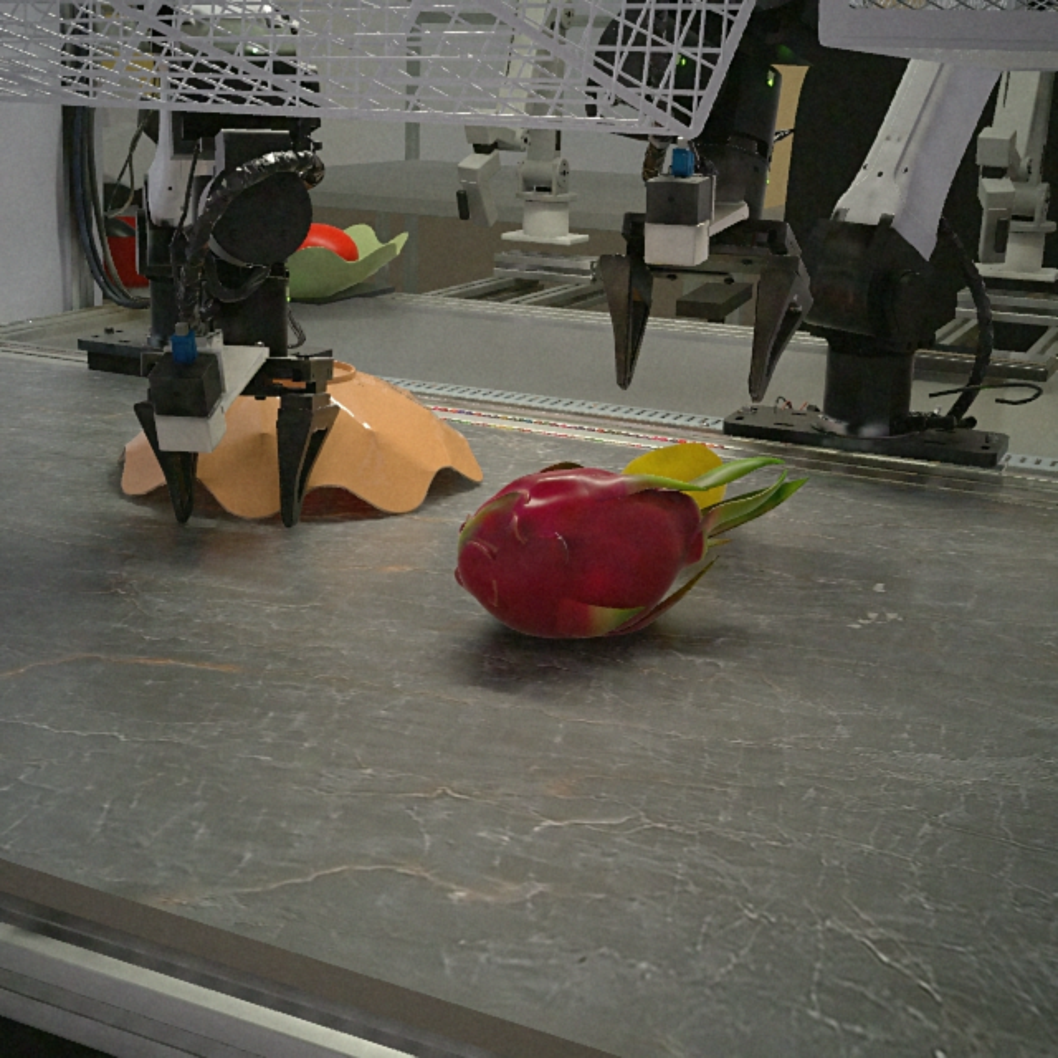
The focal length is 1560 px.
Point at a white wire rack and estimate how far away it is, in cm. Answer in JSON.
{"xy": [199, 42], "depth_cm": 44.2}
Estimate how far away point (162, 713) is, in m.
0.68
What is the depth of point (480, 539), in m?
0.76
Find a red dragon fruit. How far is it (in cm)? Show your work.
Location: (554, 581)
Opposite edges: (631, 474), (634, 631)
Span in pixels = sqrt((634 - 631)^2 + (631 - 474)^2) = 157 px
Physical span: about 8.1 cm
Depth = focal length * physical span / span in pixels = 1560 * 8.1 / 157 = 80.5 cm
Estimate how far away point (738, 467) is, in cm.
81.3
